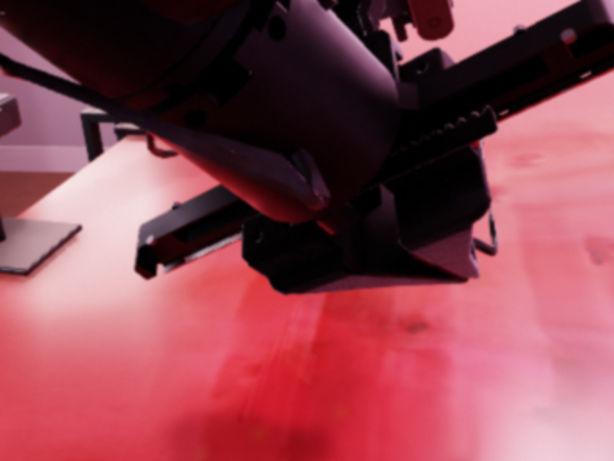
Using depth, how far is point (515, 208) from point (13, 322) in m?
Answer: About 0.396 m.
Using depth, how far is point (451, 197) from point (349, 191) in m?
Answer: About 0.031 m.
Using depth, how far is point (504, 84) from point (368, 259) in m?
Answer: About 0.069 m.
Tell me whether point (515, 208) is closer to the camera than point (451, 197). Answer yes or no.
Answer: No
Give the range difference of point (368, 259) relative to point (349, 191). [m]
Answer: Roughly 0.036 m farther from the camera.
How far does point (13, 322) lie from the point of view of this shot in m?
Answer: Approximately 0.527 m.
